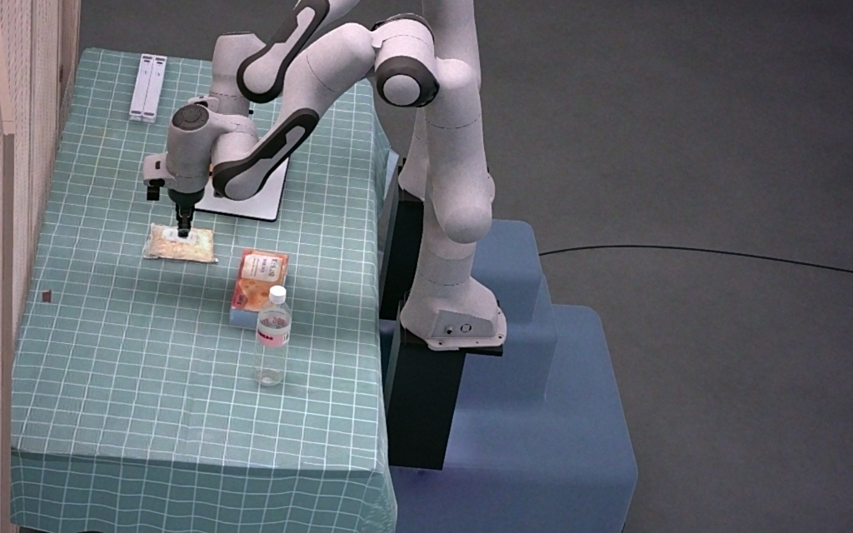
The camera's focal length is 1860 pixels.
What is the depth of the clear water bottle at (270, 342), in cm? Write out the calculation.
True span ≈ 6.5 cm
Edges: (255, 341), (288, 345)
Span in the image = sqrt((288 - 255)^2 + (345 - 341)^2) = 33 px
Depth = focal length * true span / span in the image = 1860 * 6.5 / 33 = 366.4 cm
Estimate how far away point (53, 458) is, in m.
3.456
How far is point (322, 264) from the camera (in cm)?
401.2
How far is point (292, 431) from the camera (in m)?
3.585
